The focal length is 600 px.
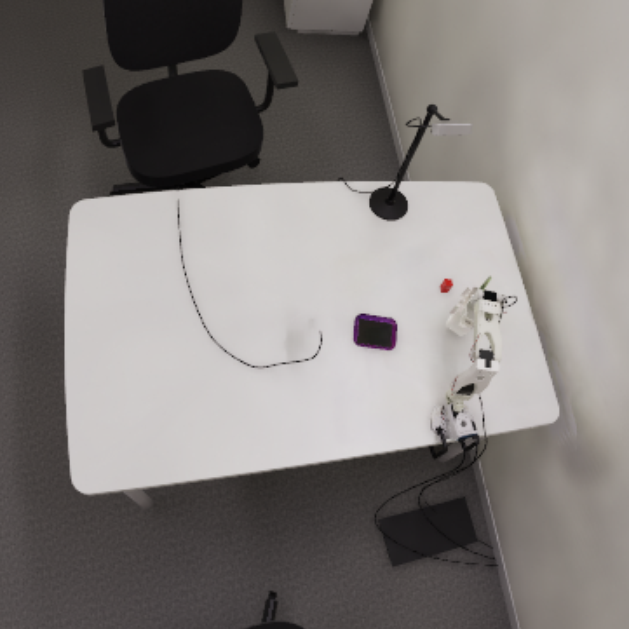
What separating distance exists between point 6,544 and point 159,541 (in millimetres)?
554

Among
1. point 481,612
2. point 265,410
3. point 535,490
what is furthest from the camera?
point 481,612

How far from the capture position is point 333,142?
2.621 metres

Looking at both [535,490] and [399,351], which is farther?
[535,490]

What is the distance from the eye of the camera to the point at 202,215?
1523mm

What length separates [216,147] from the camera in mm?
1921

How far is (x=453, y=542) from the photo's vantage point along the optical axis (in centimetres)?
193.2

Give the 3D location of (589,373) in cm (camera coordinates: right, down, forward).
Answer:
(67.9, 14.1, 135.8)

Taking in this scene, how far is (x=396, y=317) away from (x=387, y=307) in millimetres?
35

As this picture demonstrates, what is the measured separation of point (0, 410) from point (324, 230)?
133.3cm

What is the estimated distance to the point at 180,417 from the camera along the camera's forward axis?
1298 millimetres

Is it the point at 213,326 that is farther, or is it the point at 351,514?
the point at 351,514

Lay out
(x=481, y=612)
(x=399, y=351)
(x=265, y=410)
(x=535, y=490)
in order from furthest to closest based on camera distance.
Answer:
(x=481, y=612) → (x=535, y=490) → (x=399, y=351) → (x=265, y=410)

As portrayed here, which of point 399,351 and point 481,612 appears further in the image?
point 481,612

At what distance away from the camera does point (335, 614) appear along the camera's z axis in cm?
179.6

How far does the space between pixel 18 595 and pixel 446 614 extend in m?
1.479

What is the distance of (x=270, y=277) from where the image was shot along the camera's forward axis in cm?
147.2

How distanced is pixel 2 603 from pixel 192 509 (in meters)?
0.762

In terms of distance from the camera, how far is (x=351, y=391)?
137.6 centimetres

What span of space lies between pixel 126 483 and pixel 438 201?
1.105 metres

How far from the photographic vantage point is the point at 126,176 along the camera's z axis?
94.45 inches

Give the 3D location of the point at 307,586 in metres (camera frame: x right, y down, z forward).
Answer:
(-0.050, 0.887, 1.827)

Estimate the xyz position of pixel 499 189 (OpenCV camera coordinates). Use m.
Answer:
(0.558, -0.398, 1.757)
